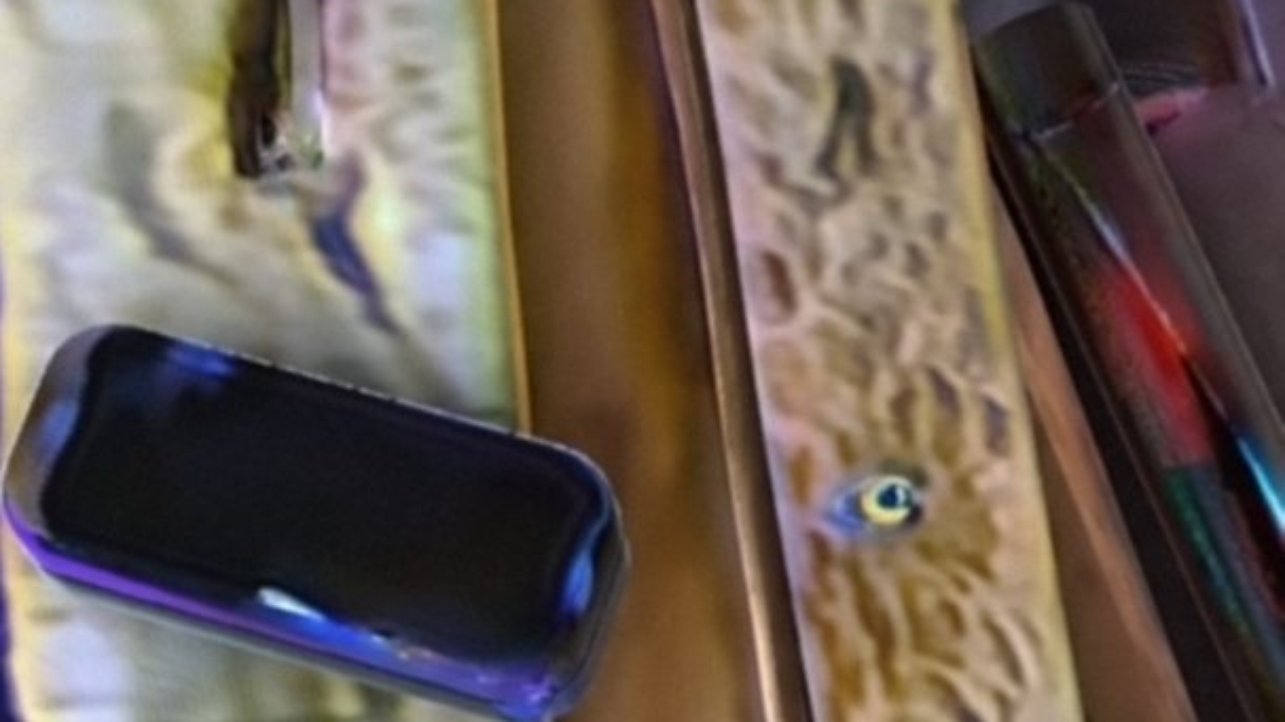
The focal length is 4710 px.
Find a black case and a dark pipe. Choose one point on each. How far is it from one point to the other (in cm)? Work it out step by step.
Black case: at (454, 511), depth ≈ 93.5 cm
Dark pipe: at (1099, 253), depth ≈ 105.5 cm
Gap in the image plane ≈ 16.2 cm
Depth gap = 105.5 − 93.5 = 12.0 cm
Straight-line distance = √(gap in the image plane² + depth gap²) = √(16.2² + 12.0²) = 20.2 cm
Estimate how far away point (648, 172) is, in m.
1.017
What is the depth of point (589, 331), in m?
1.007
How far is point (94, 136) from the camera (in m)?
0.996
